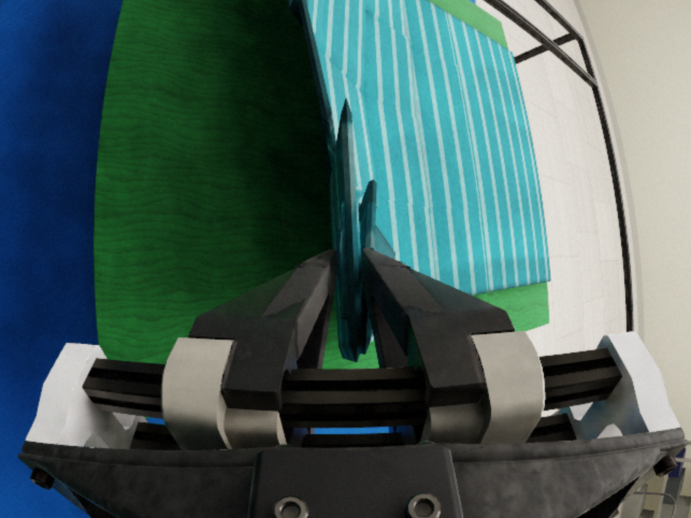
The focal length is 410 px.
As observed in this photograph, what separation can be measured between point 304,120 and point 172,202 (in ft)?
0.383

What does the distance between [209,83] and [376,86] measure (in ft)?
0.439

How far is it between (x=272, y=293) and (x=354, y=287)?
0.040 m

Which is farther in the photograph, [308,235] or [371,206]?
[308,235]

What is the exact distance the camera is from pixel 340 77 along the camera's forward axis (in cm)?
25.2

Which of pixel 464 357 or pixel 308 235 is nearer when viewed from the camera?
pixel 464 357

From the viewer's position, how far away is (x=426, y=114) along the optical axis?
0.360 metres

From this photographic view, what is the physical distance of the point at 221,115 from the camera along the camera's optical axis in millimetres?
248

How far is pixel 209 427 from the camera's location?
6.9 cm

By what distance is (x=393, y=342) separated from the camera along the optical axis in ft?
0.425

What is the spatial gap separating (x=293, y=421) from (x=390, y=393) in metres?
0.022

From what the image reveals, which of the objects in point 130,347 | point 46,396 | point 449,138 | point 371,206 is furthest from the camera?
point 449,138

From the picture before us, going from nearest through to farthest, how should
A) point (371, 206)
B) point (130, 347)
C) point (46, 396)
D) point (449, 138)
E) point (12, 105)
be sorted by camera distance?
point (46, 396)
point (371, 206)
point (130, 347)
point (12, 105)
point (449, 138)

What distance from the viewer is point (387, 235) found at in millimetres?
293

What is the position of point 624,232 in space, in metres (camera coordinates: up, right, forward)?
(0.072, 0.812, 0.983)

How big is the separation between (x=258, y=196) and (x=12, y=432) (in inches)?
10.52

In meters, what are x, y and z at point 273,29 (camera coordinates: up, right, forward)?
(0.177, -0.056, 0.276)

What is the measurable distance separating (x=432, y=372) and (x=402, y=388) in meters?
0.014

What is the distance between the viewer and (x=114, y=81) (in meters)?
0.205

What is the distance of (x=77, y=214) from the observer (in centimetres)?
26.7

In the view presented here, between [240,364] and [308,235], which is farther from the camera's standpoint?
[308,235]

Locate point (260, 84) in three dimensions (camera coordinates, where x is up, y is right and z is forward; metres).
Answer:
(0.124, -0.061, 0.266)

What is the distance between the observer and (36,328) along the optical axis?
0.240 meters
